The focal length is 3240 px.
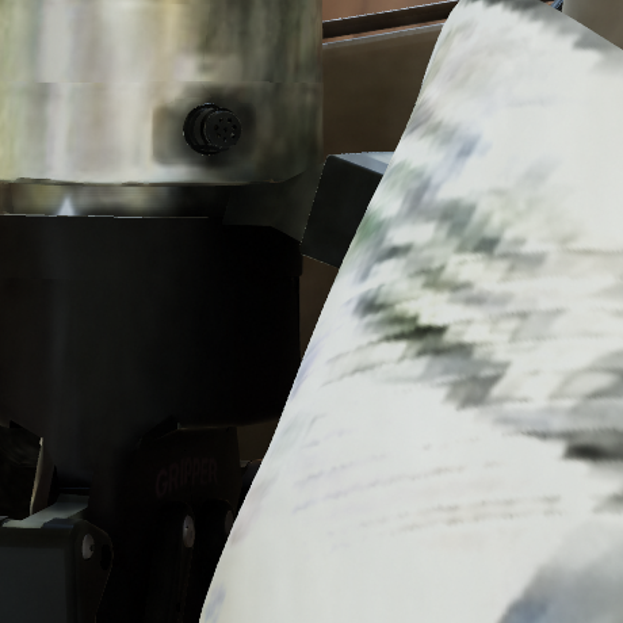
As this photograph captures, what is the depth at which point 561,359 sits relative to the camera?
0.54 metres

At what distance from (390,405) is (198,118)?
0.573 ft

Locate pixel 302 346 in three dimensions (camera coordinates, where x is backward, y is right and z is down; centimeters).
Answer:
(-94.8, -0.3, 1.0)

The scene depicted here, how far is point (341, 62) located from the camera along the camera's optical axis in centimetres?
103.8

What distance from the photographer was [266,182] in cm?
75.2

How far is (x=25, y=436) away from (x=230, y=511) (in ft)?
0.31

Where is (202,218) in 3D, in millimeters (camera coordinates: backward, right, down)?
(-726, -24, -21)

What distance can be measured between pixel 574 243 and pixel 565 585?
7.6 centimetres

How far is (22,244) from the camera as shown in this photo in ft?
2.40

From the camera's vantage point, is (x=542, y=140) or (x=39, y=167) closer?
(x=542, y=140)

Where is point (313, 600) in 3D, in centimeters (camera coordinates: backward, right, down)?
(-53.4, 0.0, 4.7)

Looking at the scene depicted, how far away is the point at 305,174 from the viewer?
699mm

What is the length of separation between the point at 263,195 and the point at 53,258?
5.0cm

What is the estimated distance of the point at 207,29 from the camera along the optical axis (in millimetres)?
718

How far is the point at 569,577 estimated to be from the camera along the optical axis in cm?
51.1

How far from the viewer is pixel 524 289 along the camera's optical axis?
0.56 m

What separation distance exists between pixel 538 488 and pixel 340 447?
0.04 m

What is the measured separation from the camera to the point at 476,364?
0.55m

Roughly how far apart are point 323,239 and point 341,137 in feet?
1.06
